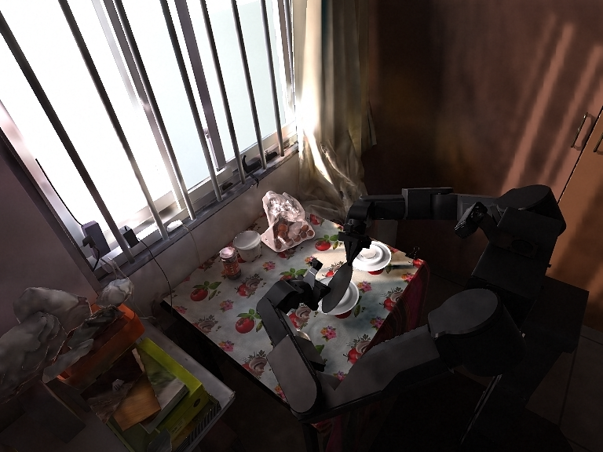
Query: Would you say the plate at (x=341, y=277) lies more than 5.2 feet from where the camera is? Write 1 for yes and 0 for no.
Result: 0
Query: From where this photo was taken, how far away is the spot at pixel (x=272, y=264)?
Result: ~5.1 feet.
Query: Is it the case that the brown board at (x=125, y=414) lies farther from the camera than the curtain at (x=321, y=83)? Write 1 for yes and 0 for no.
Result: 0
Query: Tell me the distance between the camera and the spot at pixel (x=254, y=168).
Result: ~5.7 feet.
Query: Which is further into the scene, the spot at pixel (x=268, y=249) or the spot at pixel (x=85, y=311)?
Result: The spot at pixel (x=268, y=249).
